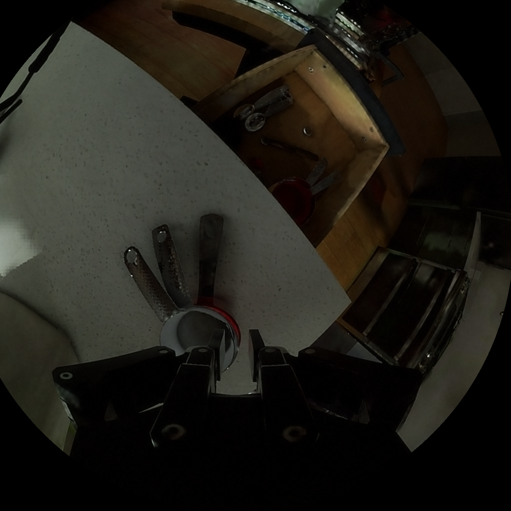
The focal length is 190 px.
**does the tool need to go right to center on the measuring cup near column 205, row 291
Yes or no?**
no

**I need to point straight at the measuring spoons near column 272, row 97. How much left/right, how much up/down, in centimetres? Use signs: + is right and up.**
6.7, 36.2

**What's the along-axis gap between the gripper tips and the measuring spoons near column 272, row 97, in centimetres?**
11.4

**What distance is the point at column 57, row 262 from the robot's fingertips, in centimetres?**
19.7

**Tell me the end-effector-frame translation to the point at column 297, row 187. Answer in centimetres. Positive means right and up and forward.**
10.6, 19.0, 16.8

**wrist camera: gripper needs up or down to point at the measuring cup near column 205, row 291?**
up

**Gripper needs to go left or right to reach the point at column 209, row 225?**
left

